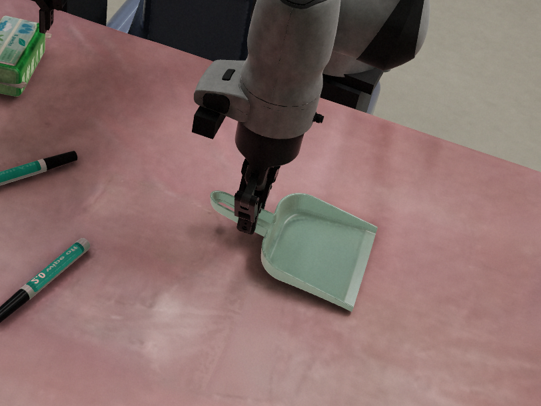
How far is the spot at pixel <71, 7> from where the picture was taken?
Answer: 1.533 m
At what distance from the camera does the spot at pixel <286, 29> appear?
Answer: 0.908 m
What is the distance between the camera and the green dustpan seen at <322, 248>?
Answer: 1.168 m
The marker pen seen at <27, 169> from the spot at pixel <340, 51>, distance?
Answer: 0.424 m
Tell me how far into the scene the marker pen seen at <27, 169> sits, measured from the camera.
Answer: 1.164 m
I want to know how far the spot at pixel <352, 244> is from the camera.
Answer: 1.179 m
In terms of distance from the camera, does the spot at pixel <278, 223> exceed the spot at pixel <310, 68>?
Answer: yes
